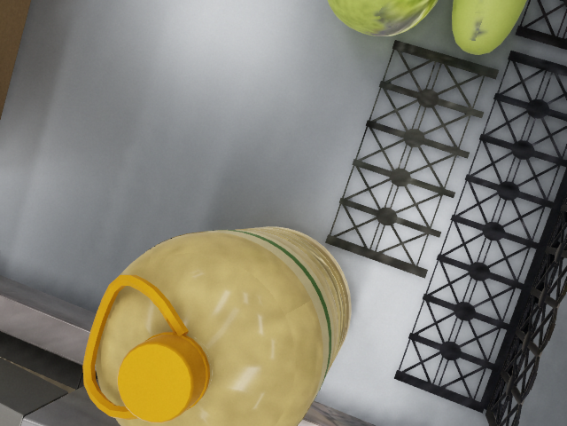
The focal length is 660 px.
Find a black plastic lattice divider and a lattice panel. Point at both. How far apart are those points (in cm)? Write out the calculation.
Black plastic lattice divider: pixel (539, 270), depth ≈ 65.2 cm
Lattice panel: pixel (401, 177), depth ≈ 68.5 cm
Gap across the image ≈ 16.1 cm
Depth gap = 68.5 − 65.2 = 3.3 cm
Distance = √(gap across the image² + depth gap²) = √(16.1² + 3.3²) = 16.4 cm
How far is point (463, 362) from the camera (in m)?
0.676
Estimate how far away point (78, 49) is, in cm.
76.0
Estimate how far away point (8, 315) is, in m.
0.703
